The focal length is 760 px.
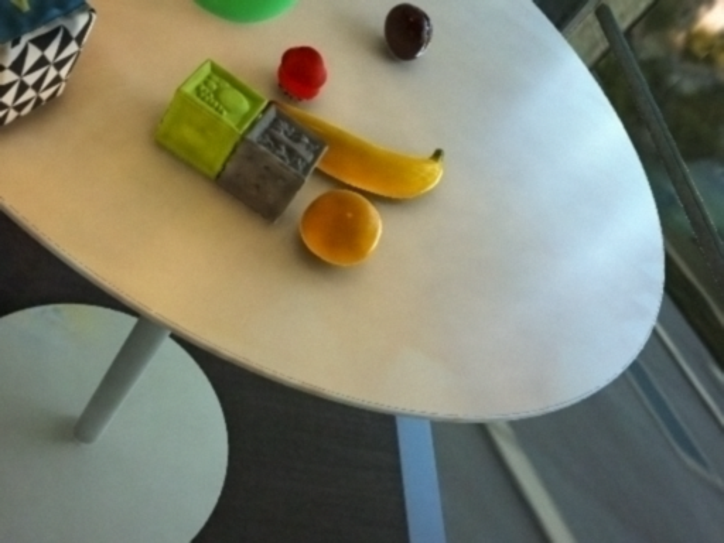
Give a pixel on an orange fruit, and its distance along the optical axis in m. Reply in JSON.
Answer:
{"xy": [323, 222], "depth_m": 0.551}

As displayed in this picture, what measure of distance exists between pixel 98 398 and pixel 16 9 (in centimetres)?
104.3

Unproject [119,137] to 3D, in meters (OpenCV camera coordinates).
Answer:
(-0.177, -0.098, 0.553)

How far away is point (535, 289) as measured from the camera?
719mm

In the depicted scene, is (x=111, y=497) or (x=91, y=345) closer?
(x=111, y=497)

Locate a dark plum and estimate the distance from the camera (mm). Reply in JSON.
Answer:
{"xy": [412, 33], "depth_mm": 799}

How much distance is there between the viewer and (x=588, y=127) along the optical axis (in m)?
0.994

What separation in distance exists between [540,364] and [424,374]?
0.441 ft

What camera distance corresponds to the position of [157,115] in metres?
0.587

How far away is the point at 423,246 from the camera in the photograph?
667 mm

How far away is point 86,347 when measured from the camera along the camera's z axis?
1.620 m

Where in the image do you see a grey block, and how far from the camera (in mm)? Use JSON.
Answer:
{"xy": [297, 150], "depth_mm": 565}

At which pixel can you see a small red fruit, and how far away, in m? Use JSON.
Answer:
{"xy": [296, 78], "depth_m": 0.660}

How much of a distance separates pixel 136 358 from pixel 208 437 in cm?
44.2

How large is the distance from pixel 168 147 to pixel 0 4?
0.152m

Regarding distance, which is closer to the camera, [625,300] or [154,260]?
[154,260]

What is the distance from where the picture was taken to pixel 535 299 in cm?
71.0

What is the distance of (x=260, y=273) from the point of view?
55.0cm

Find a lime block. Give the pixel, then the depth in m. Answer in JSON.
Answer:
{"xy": [218, 109], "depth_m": 0.548}

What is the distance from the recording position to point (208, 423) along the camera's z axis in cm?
166.7

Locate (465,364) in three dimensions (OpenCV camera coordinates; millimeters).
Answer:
(83, 74, 609)

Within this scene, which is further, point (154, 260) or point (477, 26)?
point (477, 26)
